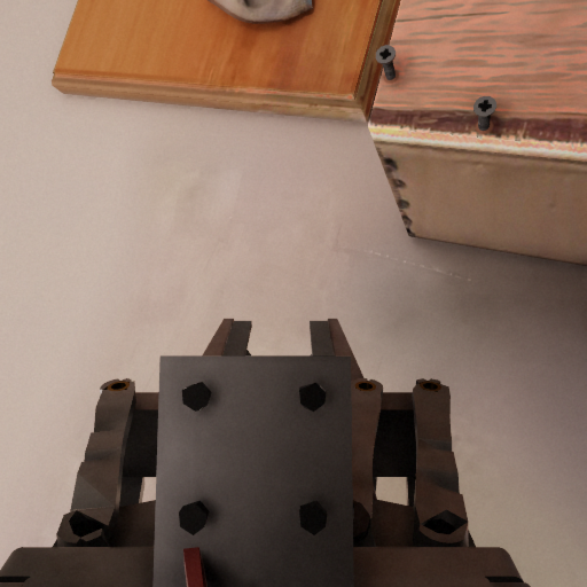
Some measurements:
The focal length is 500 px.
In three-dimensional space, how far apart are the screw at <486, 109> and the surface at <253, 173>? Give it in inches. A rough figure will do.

9 in

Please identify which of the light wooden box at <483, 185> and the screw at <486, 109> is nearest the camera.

the screw

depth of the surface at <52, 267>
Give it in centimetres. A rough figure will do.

43 cm

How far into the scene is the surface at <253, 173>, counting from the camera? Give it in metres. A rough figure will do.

0.38 m

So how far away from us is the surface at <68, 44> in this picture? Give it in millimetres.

436 mm

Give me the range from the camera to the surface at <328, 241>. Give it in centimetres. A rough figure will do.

35 cm

